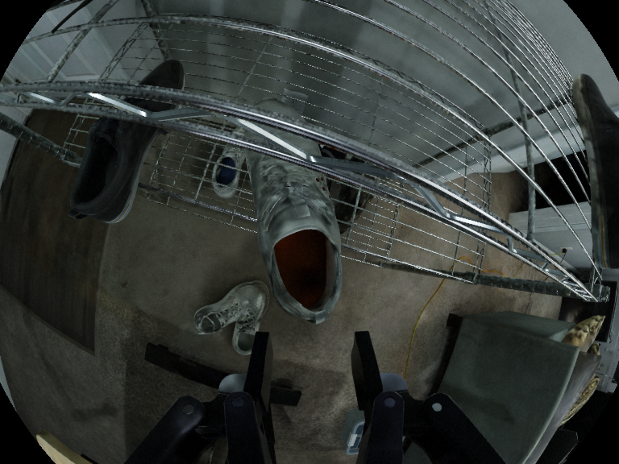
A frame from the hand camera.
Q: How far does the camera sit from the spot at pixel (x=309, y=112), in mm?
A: About 736 millimeters.
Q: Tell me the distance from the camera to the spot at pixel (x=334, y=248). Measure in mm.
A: About 270 millimeters.
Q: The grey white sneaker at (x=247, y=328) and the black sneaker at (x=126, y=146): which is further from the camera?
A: The grey white sneaker.
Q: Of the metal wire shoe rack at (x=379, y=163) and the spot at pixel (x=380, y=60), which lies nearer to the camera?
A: The metal wire shoe rack at (x=379, y=163).
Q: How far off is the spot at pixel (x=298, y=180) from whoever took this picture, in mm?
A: About 259 millimeters.
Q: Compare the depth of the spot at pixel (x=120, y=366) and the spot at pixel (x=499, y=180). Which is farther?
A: The spot at pixel (x=499, y=180).
